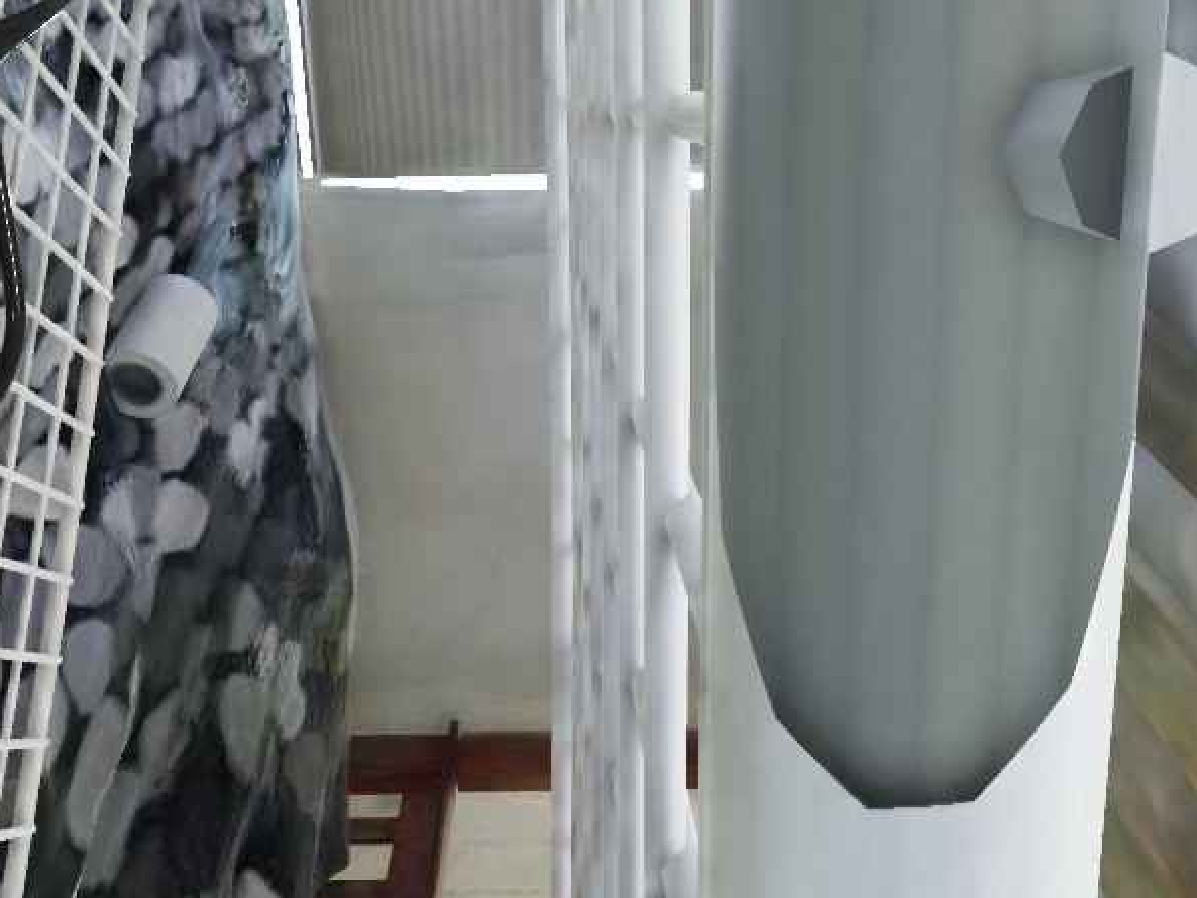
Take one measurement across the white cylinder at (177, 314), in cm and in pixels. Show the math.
Physical size ≈ 5.9 cm
Endpoints: (141, 296), (211, 331)
Size in pixels = √((211 − 141)² + (331 − 296)²) = 78 px
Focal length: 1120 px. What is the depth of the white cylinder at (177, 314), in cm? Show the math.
Depth = focal length × physical size / size in pixels = 1120 × 5.9 / 78 = 84.7 cm
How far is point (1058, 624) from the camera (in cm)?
2.0
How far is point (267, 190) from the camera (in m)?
1.121
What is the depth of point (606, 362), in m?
0.130
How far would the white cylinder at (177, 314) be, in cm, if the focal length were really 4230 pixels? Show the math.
Depth = focal length × physical size / size in pixels = 4230 × 5.9 / 78 = 320.0 cm
